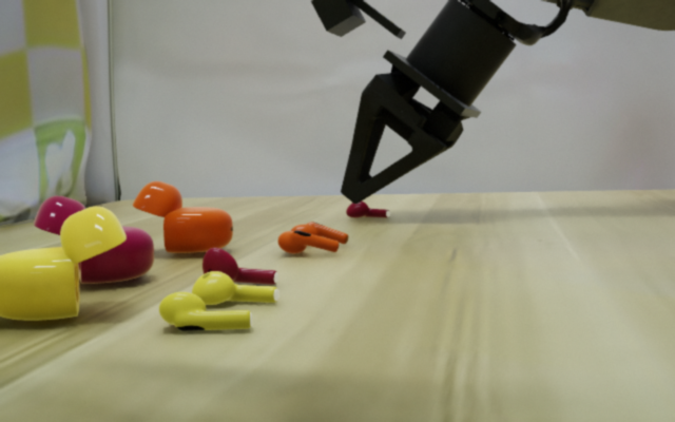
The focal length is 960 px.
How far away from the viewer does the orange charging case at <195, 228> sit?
0.519m
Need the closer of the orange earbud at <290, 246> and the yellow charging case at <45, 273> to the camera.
the yellow charging case
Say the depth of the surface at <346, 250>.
0.529m
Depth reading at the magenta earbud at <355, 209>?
0.708m
